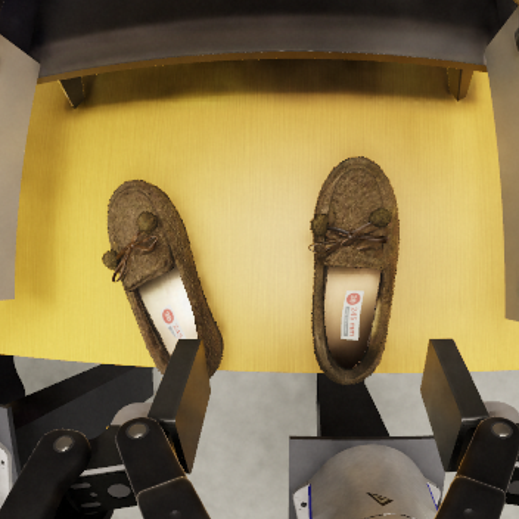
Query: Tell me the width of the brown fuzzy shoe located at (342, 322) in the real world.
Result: I'd put it at 3.4 inches.
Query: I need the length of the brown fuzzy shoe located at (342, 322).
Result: Approximately 9.4 inches.
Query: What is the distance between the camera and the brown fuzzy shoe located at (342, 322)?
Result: It's roughly 18.9 inches from the lens.
